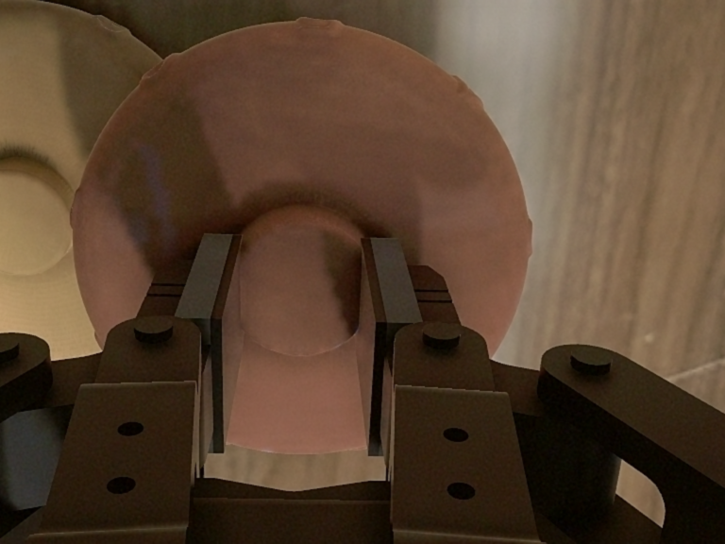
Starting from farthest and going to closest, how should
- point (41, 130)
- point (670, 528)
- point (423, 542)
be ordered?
point (41, 130) > point (670, 528) > point (423, 542)

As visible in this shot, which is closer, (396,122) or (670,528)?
(670,528)

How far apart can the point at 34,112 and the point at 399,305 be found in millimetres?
112

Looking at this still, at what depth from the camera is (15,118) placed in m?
0.198

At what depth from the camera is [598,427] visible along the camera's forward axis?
104mm

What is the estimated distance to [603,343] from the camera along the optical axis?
9.82 inches

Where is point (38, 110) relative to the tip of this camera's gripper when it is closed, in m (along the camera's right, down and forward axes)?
(-0.062, -0.041, 0.043)

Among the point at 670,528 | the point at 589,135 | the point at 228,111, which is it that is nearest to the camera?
the point at 670,528

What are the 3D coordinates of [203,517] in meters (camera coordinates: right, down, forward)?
(-0.015, 0.023, 0.083)

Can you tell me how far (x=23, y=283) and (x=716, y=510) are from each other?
171 millimetres

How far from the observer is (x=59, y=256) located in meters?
0.203

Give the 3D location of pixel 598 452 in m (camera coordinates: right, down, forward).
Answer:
(0.029, 0.022, 0.111)

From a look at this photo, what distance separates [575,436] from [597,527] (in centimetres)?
1.3

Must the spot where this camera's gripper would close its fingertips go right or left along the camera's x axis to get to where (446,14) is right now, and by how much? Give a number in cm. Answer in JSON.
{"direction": "right", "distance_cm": 3.1}

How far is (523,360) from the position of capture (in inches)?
9.86

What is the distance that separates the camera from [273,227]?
0.489 ft

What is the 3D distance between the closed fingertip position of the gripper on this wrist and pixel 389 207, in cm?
2.3

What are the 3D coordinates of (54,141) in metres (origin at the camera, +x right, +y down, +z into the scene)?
(-0.070, -0.030, 0.200)

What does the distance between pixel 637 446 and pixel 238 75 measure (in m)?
0.087

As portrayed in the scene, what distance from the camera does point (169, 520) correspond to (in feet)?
0.240

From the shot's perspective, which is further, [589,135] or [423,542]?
[589,135]

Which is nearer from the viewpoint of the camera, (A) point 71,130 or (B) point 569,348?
(B) point 569,348

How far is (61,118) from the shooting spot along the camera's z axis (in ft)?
0.650

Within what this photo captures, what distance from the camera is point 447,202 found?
15.8 centimetres

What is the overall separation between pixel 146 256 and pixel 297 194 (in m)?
0.030

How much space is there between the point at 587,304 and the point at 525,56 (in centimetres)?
7.0

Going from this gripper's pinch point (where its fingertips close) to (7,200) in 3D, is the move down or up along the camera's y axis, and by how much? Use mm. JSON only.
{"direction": "up", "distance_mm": 21}
